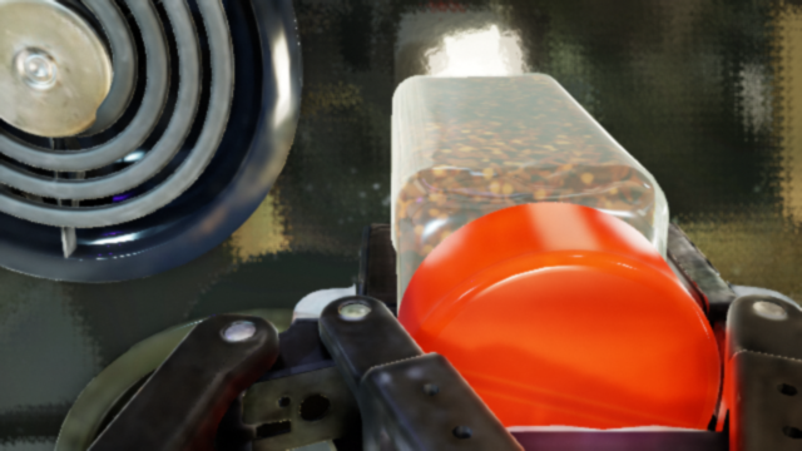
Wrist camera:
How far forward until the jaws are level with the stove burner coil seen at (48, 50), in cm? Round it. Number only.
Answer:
11
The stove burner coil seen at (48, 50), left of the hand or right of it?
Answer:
left
